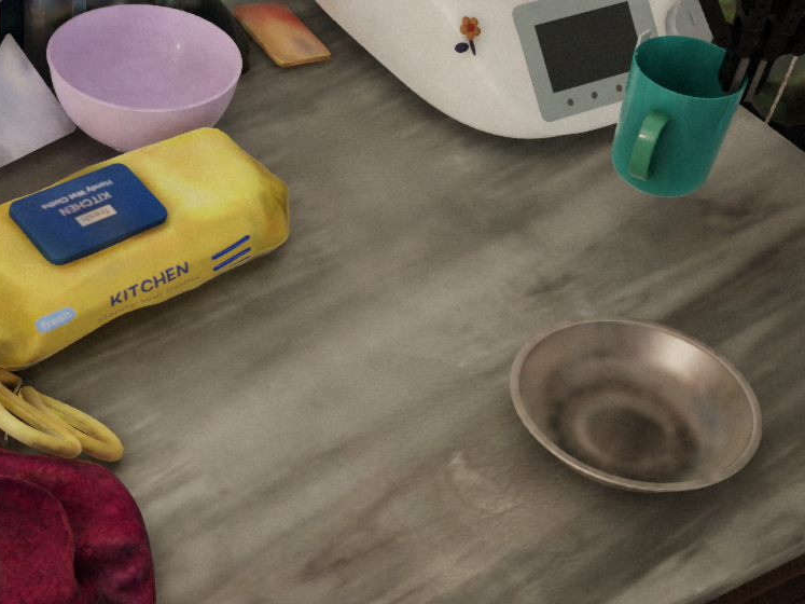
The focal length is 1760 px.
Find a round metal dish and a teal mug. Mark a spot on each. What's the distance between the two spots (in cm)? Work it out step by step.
Round metal dish: pixel (678, 399), depth ≈ 121.9 cm
Teal mug: pixel (678, 154), depth ≈ 129.7 cm
Difference across the image ≈ 18.2 cm
Depth difference = 129.7 - 121.9 = 7.8 cm
Distance = √(difference across the image² + depth difference²) = √(18.2² + 7.8²) = 19.8 cm
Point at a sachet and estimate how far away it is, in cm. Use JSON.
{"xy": [278, 44], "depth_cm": 149.9}
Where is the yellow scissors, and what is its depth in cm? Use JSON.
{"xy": [43, 411], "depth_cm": 112.6}
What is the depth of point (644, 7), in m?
1.450
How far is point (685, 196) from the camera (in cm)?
140.3
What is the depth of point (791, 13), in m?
1.242
